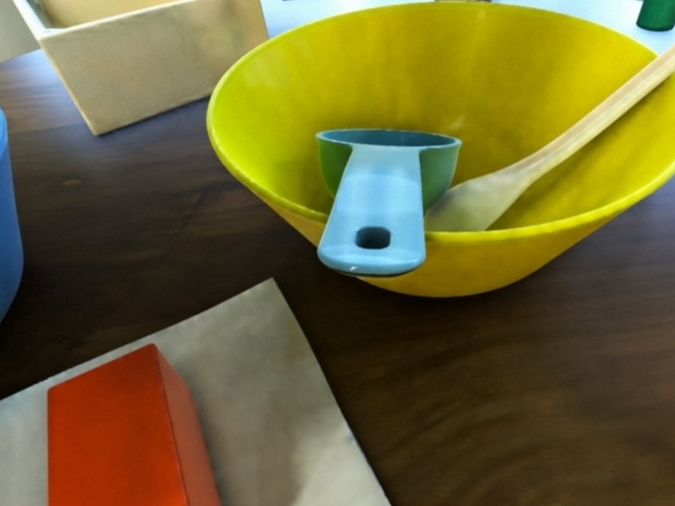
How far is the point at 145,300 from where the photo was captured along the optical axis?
0.194m

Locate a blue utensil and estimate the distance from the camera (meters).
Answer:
(366, 166), 0.130 meters

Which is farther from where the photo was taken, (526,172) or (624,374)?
(526,172)

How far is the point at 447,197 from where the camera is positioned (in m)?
0.175

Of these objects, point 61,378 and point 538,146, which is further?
point 538,146

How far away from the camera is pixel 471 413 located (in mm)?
141

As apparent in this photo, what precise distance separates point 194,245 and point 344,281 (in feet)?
0.252

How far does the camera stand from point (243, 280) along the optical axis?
194 millimetres

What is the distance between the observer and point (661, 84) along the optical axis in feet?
0.489

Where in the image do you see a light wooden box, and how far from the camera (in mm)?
(146, 23), 272 mm

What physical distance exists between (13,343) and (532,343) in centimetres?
20.0

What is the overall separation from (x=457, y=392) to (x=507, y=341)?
28mm

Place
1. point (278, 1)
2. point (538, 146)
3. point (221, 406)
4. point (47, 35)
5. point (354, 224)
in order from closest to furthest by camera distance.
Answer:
point (354, 224) < point (221, 406) < point (538, 146) < point (47, 35) < point (278, 1)

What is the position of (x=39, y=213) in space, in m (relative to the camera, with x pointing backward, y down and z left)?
(-0.246, -0.021, 0.154)

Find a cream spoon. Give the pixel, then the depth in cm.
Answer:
[454,213], 16.6 cm

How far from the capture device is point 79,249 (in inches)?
8.76

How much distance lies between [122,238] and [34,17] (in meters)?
0.167

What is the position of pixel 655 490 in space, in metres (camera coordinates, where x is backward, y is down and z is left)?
(-0.118, 0.068, -0.091)

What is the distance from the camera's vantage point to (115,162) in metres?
0.273

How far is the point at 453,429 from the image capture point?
0.139m
